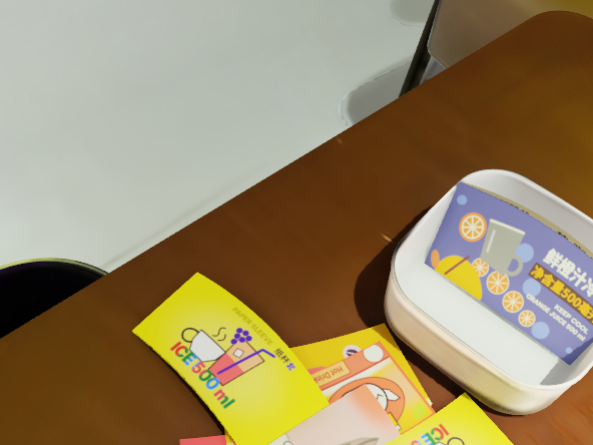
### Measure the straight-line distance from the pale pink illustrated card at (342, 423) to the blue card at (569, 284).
155mm

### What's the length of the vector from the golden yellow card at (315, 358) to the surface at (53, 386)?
155mm

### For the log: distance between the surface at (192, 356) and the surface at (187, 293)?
46mm

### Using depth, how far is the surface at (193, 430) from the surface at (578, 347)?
233mm

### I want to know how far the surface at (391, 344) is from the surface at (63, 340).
199mm

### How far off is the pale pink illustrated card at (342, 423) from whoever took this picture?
480mm

